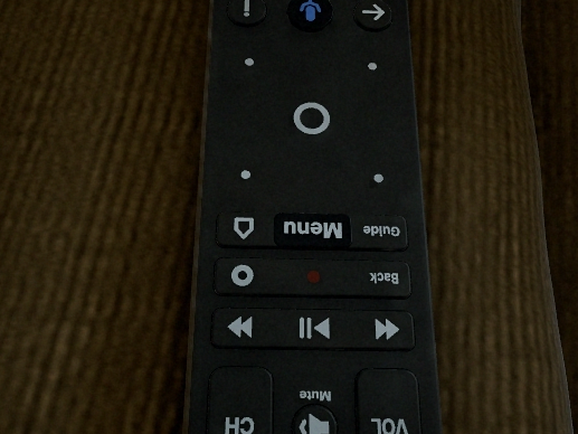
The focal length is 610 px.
farther from viewpoint the spot at pixel (191,433) vs the spot at pixel (501,57): The spot at pixel (501,57).
the spot at pixel (59,112) → the spot at pixel (409,201) length: 8.7 cm.
3D distance between the spot at pixel (295,133) and the spot at pixel (377,408): 5.4 cm.
farther item, the spot at pixel (59,112) vs the spot at pixel (295,133): The spot at pixel (59,112).
the spot at pixel (409,201) distance from lens: 11.8 cm.
range to the spot at pixel (394,299): 11.0 cm.
depth of the spot at pixel (377,408): 10.2 cm.
